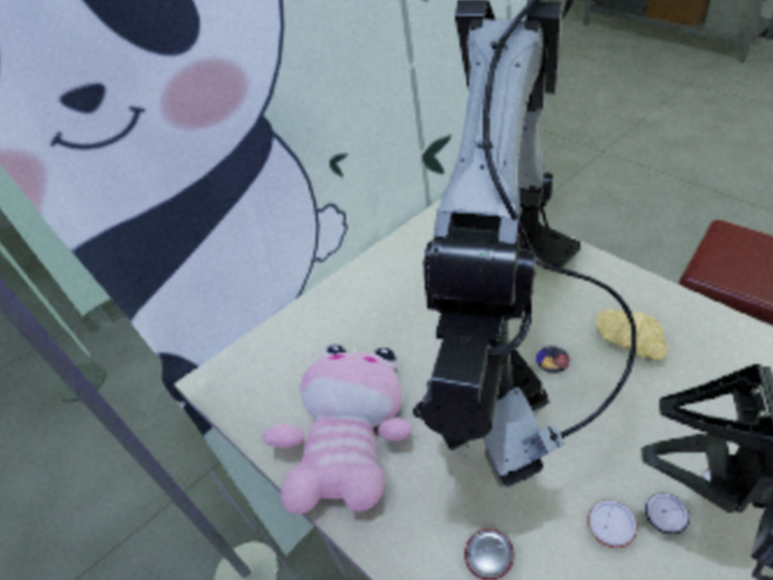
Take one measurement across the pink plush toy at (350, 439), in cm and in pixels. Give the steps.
Actual size ~ 16.6 cm
Opposite edges: (340, 498), (365, 353)
Size in the image = sqrt((365 - 340)**2 + (498 - 353)**2) = 147 px
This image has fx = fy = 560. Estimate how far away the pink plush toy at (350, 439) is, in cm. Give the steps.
Distance = focal length * actual size / size in the image = 560 * 16.6 / 147 = 63.2 cm
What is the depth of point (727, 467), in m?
0.479
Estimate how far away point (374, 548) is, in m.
0.578
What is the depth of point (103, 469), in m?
1.478
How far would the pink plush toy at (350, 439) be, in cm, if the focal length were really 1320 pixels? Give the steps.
Distance = focal length * actual size / size in the image = 1320 * 16.6 / 147 = 149.1 cm
